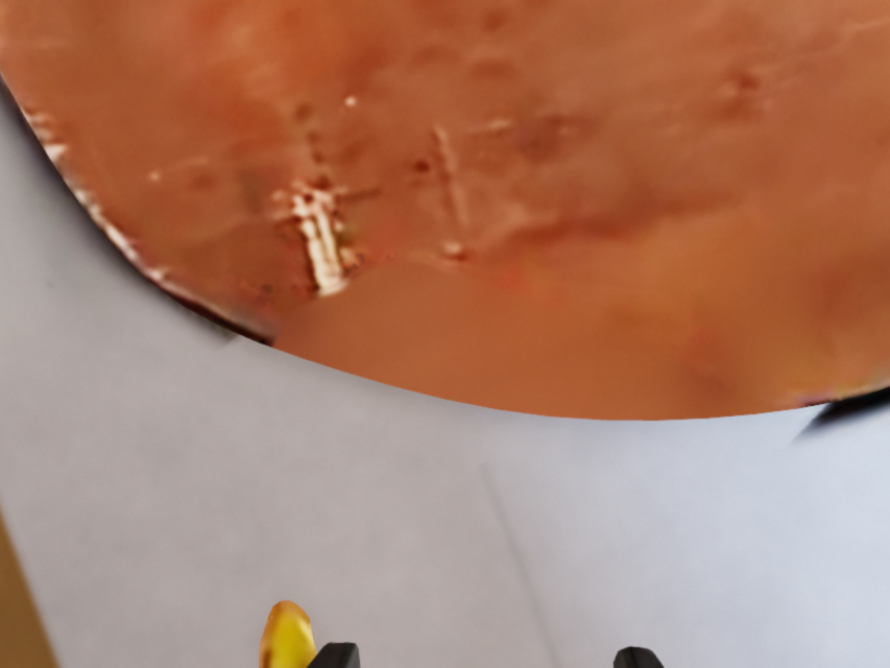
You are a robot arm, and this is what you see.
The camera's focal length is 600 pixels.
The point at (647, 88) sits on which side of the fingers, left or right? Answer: right
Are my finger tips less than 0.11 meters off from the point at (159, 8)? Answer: no
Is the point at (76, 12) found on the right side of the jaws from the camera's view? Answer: no
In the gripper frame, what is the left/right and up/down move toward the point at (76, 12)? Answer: 0.128 meters to the left, 0.102 meters up
